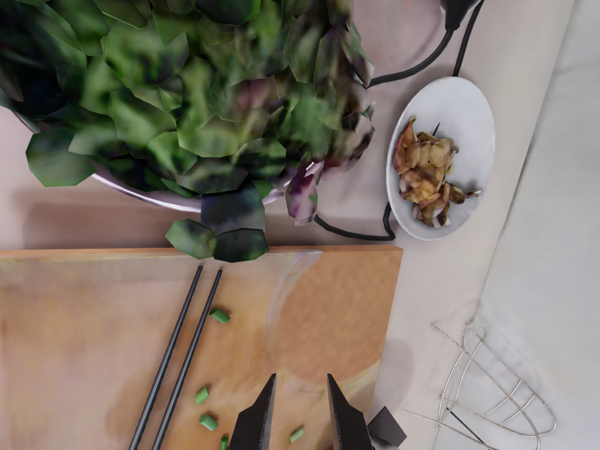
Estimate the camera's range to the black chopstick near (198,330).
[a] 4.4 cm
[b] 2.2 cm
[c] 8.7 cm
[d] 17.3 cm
[d]
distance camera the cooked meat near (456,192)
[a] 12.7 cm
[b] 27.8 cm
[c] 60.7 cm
[b]
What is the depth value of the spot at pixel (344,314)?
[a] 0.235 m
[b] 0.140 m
[a]
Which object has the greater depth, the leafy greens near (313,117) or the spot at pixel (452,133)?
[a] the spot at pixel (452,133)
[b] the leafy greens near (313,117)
[a]
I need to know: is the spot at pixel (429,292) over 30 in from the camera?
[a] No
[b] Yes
[a]
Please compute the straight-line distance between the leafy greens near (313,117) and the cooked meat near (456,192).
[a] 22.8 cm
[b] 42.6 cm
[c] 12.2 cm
[a]
